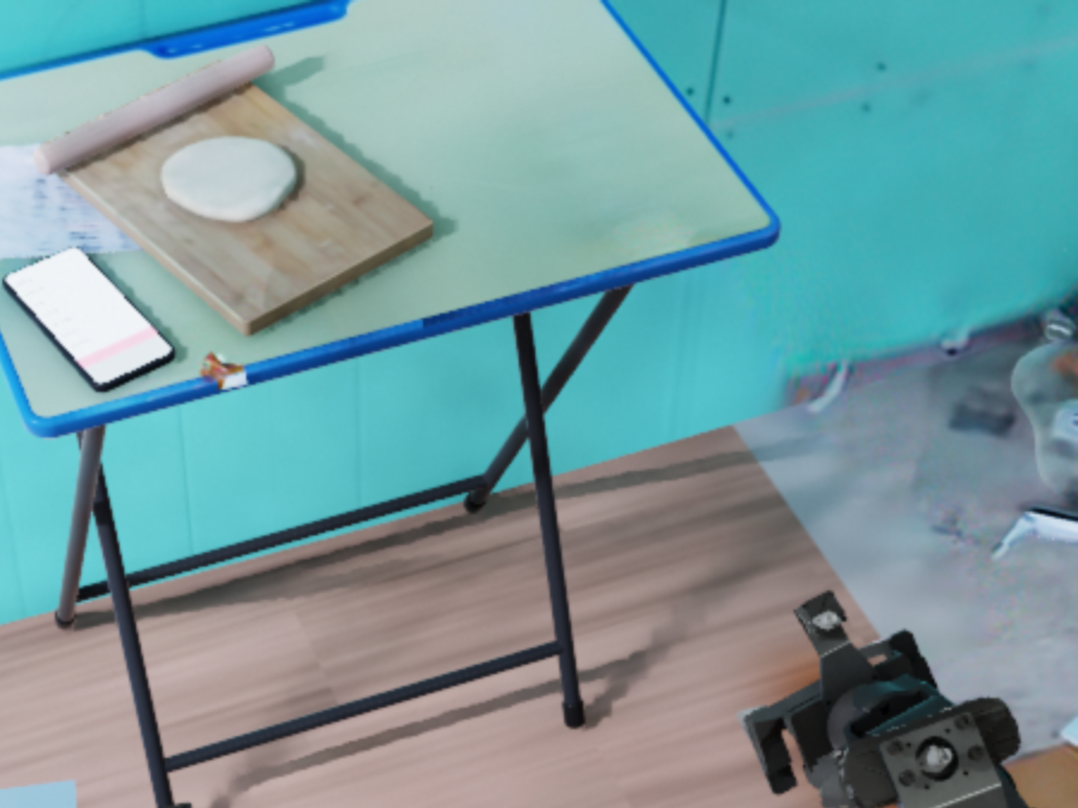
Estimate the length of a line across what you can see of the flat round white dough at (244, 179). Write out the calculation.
Actual span ≈ 11.3 cm
Endpoints: (163, 179), (296, 179)
Span in the image = 296 − 163 = 133 px
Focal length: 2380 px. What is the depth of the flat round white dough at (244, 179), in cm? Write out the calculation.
Distance from the camera = focal length × actual span ÷ span in the image = 2380 × 11.3 ÷ 133 = 202.2 cm
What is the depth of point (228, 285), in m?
1.936
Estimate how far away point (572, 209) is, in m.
2.021
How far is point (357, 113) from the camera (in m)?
2.121
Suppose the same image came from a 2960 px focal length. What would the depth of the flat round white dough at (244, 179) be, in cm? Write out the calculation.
Distance from the camera = focal length × actual span ÷ span in the image = 2960 × 11.3 ÷ 133 = 251.5 cm
